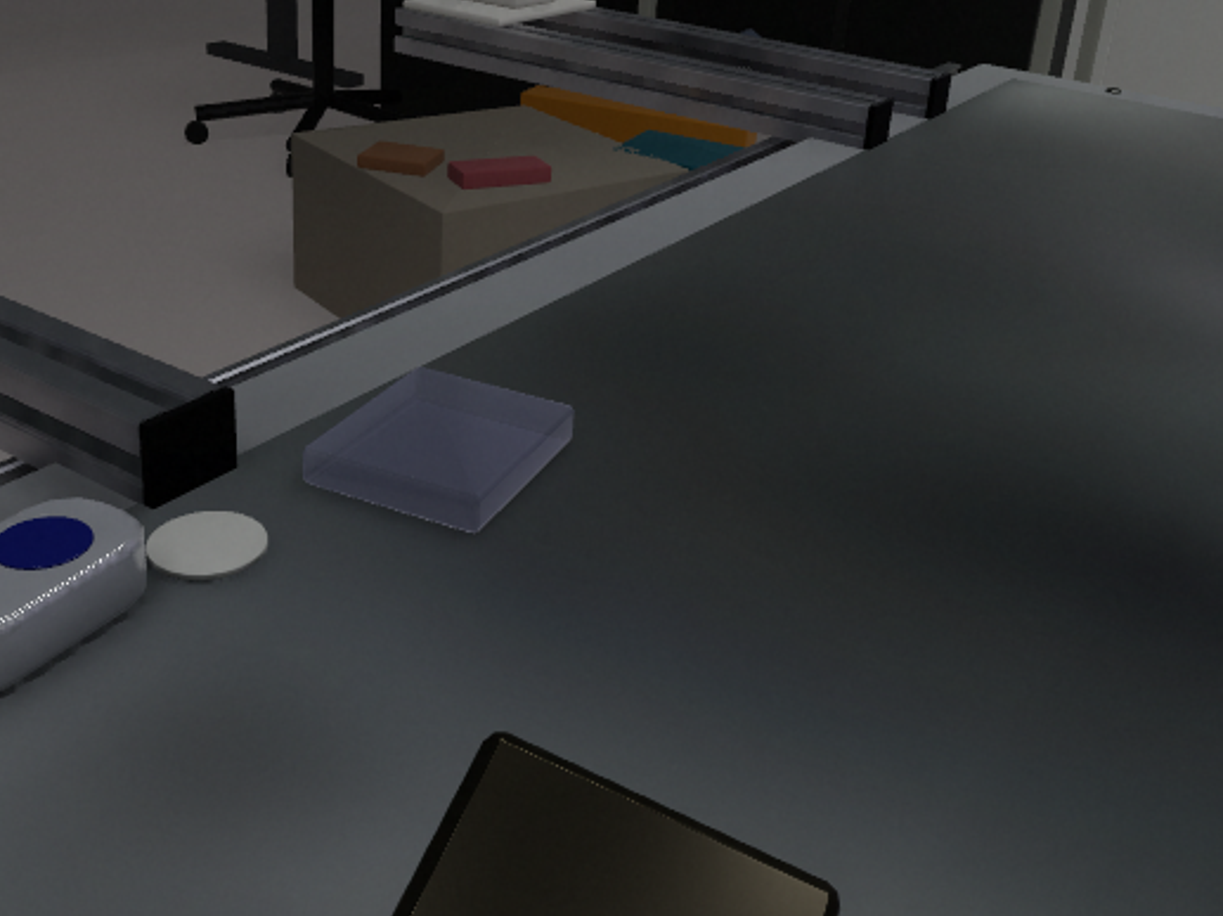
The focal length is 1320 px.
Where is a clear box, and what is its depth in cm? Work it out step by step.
Pixel: (441, 436)
Opposite edges: (338, 421), (536, 473)
Span in pixels = √((536 - 338)² + (473 - 421)²) = 205 px
Physical span ≈ 5.9 cm
Depth = focal length · physical span / span in pixels = 1320 · 5.9 / 205 = 38.0 cm
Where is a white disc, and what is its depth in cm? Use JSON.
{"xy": [192, 538], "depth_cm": 34.0}
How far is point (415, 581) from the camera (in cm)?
33.5
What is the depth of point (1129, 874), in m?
0.26
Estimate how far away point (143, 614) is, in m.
0.31
